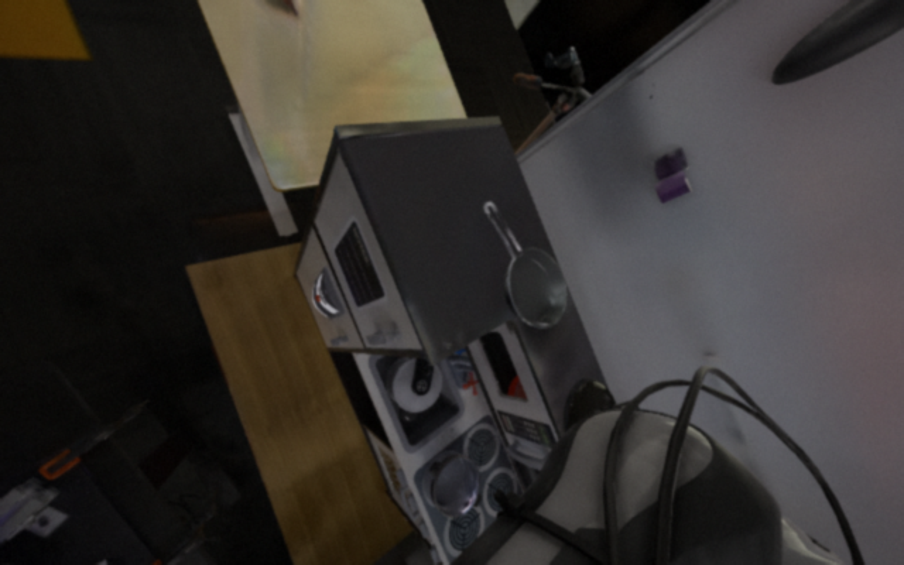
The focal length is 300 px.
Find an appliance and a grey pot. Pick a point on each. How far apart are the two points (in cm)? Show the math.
Appliance: pixel (339, 197), depth ~ 44.1 cm
Grey pot: pixel (451, 476), depth ~ 74.2 cm
Gap in the image plane ~ 62.5 cm
Depth gap = 74.2 - 44.1 = 30.1 cm
Straight-line distance = sqrt(gap in the image plane**2 + depth gap**2) = sqrt(62.5**2 + 30.1**2) = 69.4 cm
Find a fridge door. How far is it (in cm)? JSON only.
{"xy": [318, 298], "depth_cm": 68.7}
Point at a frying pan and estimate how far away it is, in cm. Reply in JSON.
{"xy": [543, 288], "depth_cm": 49.6}
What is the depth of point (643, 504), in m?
0.126
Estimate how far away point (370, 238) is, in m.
0.399
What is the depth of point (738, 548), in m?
0.115
